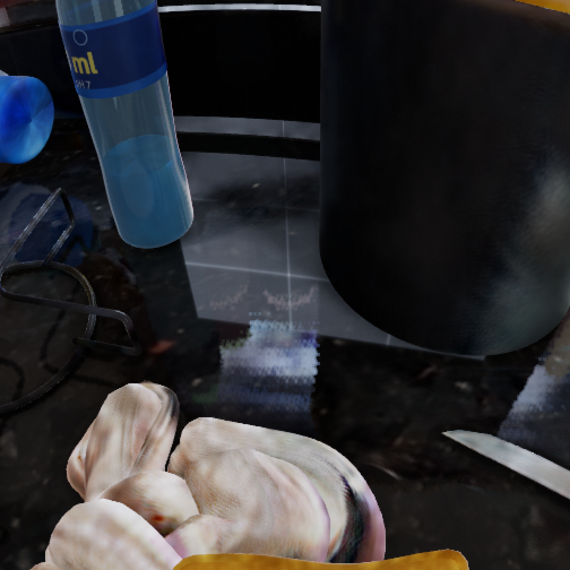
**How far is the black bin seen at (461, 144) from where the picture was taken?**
213 mm

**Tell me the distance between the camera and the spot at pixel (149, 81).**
299 mm

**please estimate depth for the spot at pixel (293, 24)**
397 mm

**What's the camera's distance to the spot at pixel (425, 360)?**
310 mm

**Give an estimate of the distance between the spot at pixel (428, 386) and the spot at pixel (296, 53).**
283 mm

